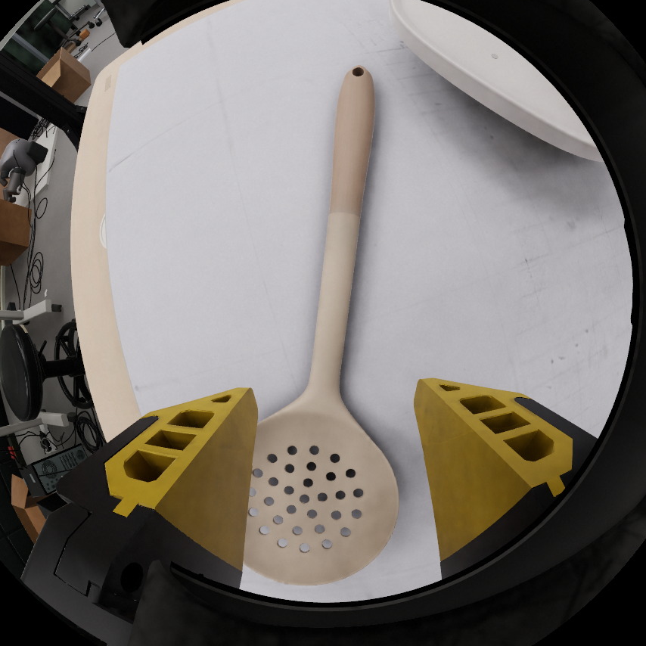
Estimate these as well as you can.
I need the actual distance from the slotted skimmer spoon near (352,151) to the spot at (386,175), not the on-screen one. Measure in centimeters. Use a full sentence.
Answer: The actual distance between the slotted skimmer spoon near (352,151) and the spot at (386,175) is close to 2.7cm.
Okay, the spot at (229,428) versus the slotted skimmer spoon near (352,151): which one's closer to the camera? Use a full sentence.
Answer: Of the spot at (229,428) and the slotted skimmer spoon near (352,151), the shallower in depth is the spot at (229,428).
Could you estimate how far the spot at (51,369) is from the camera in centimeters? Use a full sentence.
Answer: The camera is separated from the spot at (51,369) by 60.7cm.
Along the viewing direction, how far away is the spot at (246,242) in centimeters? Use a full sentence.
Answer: Seen from the camera, the spot at (246,242) lies at a depth of 16.4cm.
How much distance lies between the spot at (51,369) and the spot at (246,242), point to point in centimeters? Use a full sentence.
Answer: Between the spot at (51,369) and the spot at (246,242), the distance is 97.4cm.
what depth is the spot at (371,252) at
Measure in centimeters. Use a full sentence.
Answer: The spot at (371,252) has a depth from the camera of 15.4cm.
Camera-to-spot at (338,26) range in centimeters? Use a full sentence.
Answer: In this image, the depth of the spot at (338,26) is roughly 15.0cm.
